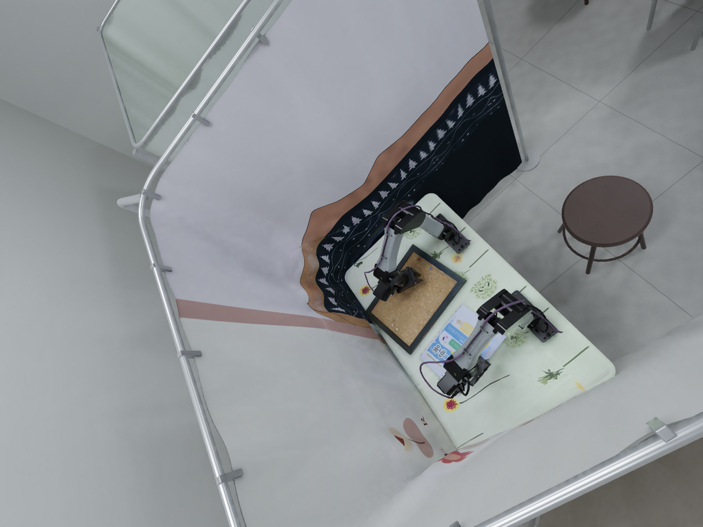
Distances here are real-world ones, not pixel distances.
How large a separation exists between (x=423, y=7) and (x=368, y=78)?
0.24m

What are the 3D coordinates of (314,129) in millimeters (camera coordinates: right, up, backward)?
(-117, 423, -1118)

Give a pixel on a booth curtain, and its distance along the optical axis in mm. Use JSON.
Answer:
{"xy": [266, 359], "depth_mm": 901}

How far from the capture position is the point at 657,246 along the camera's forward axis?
1755 millimetres

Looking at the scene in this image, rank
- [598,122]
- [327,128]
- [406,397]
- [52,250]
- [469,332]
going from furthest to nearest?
[598,122] → [52,250] → [469,332] → [406,397] → [327,128]

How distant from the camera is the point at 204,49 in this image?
202.7 centimetres

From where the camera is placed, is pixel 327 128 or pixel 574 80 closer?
pixel 327 128

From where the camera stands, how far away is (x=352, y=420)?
0.99 m

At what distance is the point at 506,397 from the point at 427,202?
0.88 metres

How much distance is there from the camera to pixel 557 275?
1.96 m

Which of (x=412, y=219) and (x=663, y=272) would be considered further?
(x=663, y=272)

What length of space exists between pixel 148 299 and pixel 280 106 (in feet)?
5.33

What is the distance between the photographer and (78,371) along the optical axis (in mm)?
1520

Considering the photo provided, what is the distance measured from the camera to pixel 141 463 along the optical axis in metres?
1.44

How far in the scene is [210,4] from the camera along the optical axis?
1892 mm

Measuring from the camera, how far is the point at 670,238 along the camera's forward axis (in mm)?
1736

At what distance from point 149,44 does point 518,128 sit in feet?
6.54

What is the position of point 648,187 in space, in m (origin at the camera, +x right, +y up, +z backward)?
(1.529, 0.392, -1.827)
